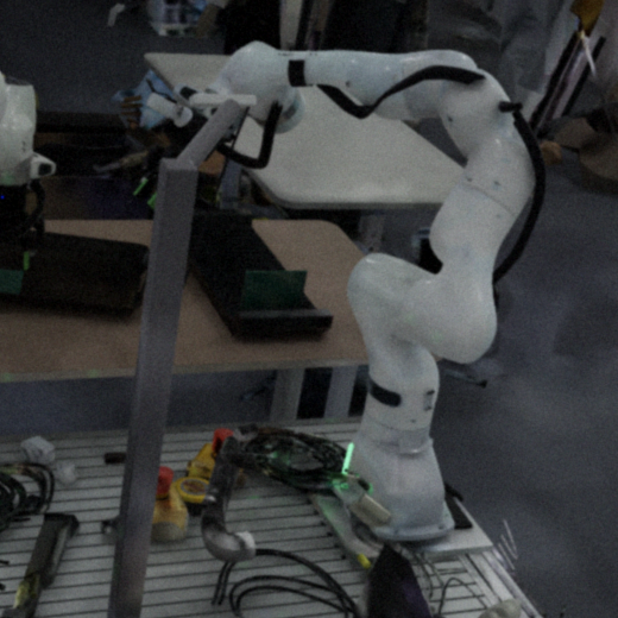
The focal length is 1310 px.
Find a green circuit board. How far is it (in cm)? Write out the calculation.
Location: (289, 284)
Edges: (242, 290), (304, 288)
Span in pixels = sqrt((304 - 242)**2 + (290 - 288)**2) = 62 px
Actual span ~ 12.0 cm
Distance from the camera = focal length * actual span / span in pixels = 1310 * 12.0 / 62 = 253.5 cm
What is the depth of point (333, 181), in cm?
314.7
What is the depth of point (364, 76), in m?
2.156
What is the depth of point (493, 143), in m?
2.033
